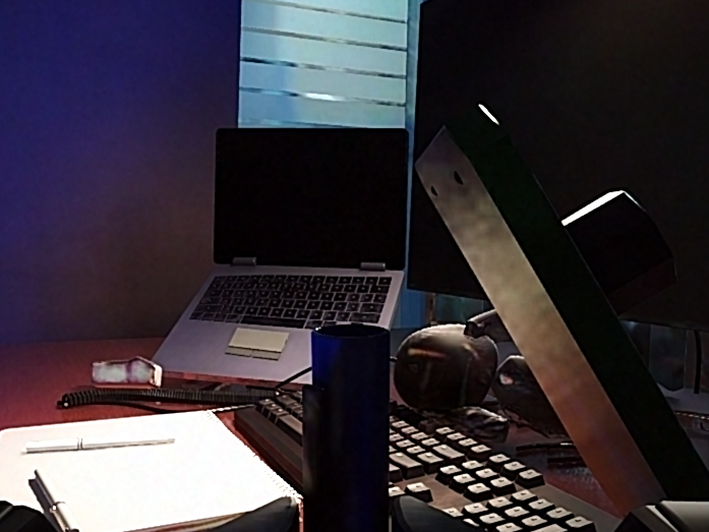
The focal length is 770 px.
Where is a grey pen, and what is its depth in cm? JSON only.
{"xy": [62, 510], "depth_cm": 52.2}
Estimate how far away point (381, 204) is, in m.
1.094
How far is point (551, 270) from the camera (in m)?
0.088
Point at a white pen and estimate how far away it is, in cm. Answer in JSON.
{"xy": [34, 446], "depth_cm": 67.3}
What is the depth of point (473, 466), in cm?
58.4
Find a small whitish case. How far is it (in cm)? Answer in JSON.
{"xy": [137, 374], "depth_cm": 94.8}
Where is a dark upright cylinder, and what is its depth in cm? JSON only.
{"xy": [351, 454], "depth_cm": 9.6}
